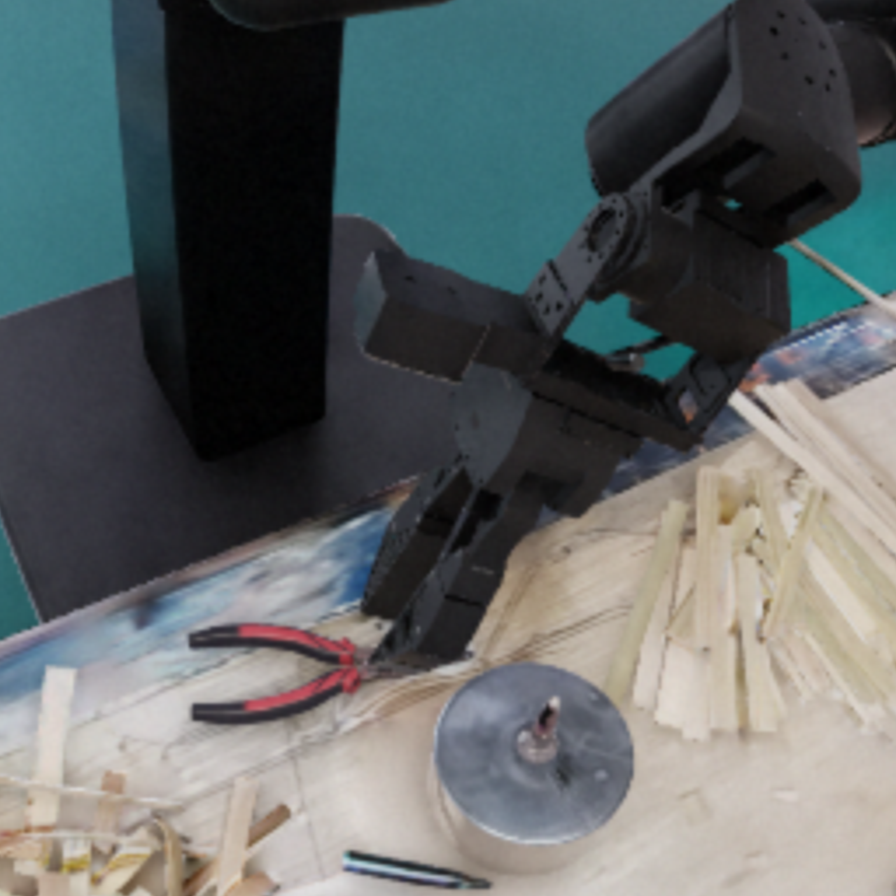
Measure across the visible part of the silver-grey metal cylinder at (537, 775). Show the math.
Physical size ≈ 9.8 cm
Edges: (441, 714), (608, 821)
Size in the image = √((608 − 441)² + (821 − 714)²) = 198 px
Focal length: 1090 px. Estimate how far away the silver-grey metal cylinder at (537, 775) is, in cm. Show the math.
Depth = focal length × physical size ÷ size in the image = 1090 × 9.8 ÷ 198 = 53.9 cm
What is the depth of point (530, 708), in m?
0.530
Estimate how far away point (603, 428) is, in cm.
48.2
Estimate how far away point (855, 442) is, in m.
0.782
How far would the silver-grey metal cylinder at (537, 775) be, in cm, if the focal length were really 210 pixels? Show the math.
Depth = focal length × physical size ÷ size in the image = 210 × 9.8 ÷ 198 = 10.4 cm
